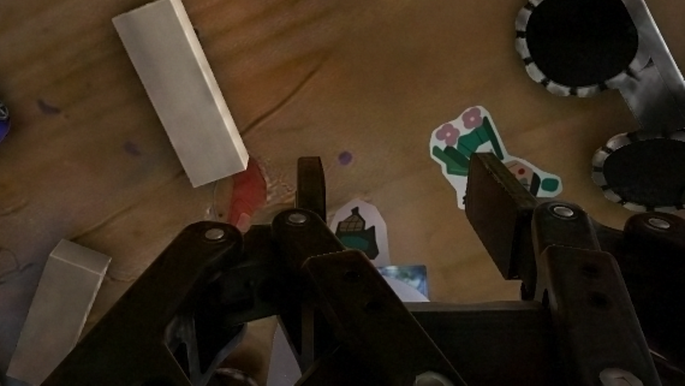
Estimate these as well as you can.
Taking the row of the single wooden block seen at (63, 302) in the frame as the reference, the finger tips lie above it.
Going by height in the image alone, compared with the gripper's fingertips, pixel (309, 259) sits lower.
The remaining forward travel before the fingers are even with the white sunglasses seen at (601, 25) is 4.6 cm.
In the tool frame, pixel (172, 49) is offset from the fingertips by 7.7 cm to the left, 3.0 cm up and 5.2 cm forward.
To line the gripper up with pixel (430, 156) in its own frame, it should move 3.0 cm to the right and 2.1 cm down.
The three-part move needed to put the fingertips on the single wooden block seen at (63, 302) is 13.7 cm to the left, 8.6 cm down and 5.1 cm forward.
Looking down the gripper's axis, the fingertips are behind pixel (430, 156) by 6.6 cm.
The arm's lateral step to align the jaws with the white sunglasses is 8.3 cm to the right.
